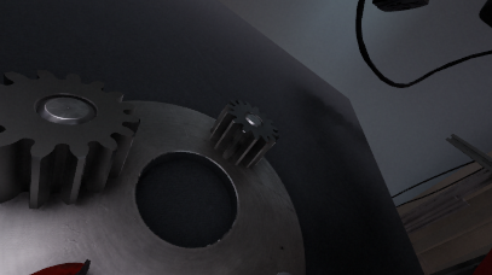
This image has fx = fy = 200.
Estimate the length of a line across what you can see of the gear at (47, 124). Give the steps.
Actual size ≈ 4.3 cm
Edges: (42, 70), (55, 192)
Size in the image = √((55 - 42)² + (192 - 70)²) = 123 px
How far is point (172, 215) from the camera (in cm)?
9.1
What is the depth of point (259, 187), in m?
0.124
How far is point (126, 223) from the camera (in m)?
0.072
